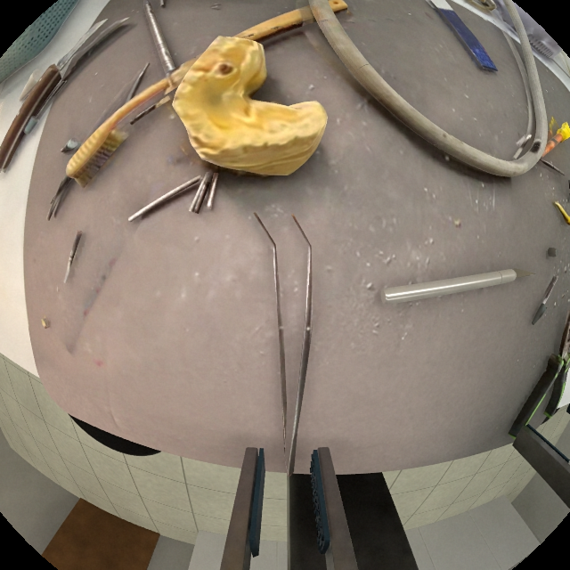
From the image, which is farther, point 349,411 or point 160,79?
point 349,411

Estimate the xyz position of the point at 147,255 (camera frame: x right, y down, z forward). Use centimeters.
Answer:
(-6.6, -1.4, 10.8)

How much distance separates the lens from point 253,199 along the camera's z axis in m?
0.104

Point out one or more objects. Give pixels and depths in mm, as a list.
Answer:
- yellow handled brush (94,158): 87 mm
- metal rod (166,62): 84 mm
- metal tweezers (309,308): 108 mm
- gray hose (332,34): 74 mm

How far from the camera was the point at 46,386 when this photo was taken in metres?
0.124

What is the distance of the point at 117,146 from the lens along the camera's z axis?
0.313 feet

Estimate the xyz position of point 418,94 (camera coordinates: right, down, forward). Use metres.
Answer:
(0.071, -0.102, 0.094)

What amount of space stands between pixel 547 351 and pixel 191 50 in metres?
0.326

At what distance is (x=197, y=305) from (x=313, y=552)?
0.291m

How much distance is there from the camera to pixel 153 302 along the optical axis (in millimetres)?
112

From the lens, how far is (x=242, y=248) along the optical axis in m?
0.108

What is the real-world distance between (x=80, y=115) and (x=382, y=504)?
477mm

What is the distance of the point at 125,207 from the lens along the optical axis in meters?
0.104

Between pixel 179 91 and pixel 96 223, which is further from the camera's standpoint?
pixel 96 223

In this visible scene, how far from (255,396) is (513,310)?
16.7 cm

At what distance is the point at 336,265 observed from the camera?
10.9 centimetres

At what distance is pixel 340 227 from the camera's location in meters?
0.106

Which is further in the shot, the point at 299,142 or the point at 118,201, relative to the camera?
the point at 118,201
